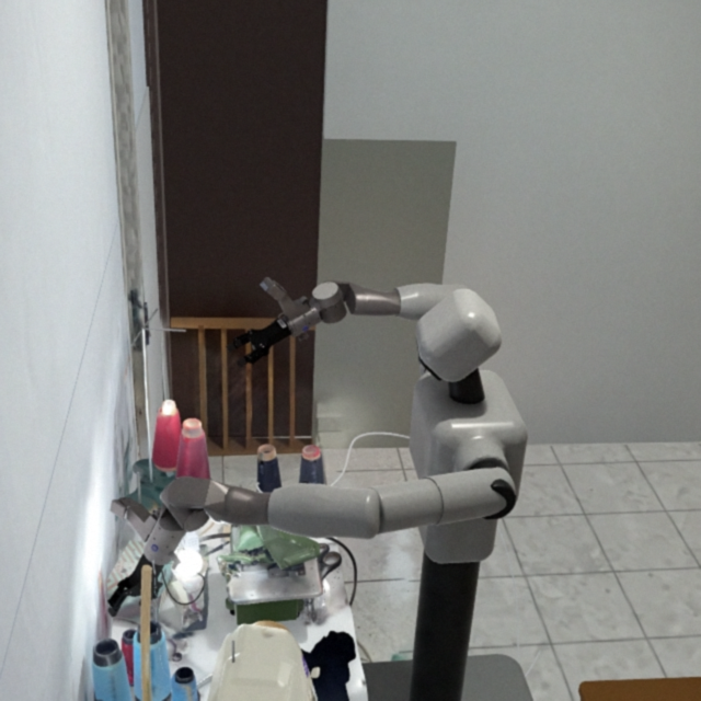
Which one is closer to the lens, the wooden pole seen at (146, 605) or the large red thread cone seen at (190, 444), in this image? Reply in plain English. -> That's the wooden pole.
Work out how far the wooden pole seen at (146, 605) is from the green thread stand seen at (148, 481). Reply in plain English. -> approx 75 centimeters
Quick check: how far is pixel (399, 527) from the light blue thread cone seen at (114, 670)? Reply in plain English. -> Estimated: 58 centimeters.
